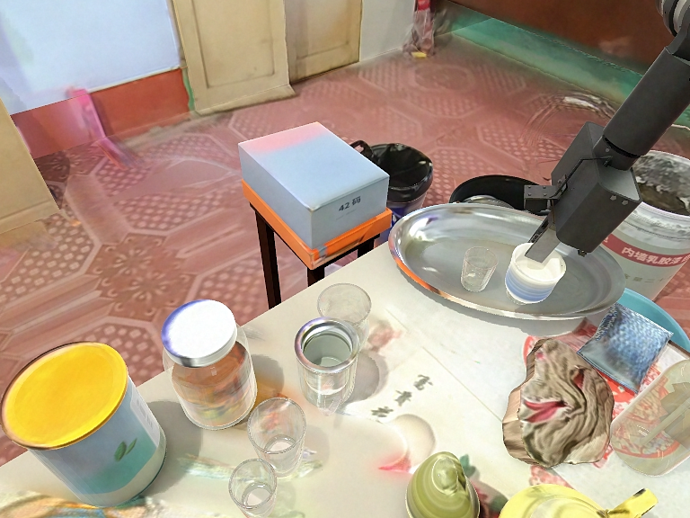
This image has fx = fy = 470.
the crumpled brown towel at (556, 400) depth value ... 564 millimeters
more distant: the spot at (559, 515) or the glass at (272, 441) ... the glass at (272, 441)
sensor-to-silver-rimmed container at (322, 346) distance ... 594 millimeters
the spot at (561, 378) depth from viewpoint ... 593 millimeters
the small blue-white cup at (526, 282) distance from viewpoint ... 562 millimeters
the tall tea can at (118, 462) distance from viewpoint ... 452 millimeters
the blue-grey box at (323, 215) depth (from camera) ... 729 millimeters
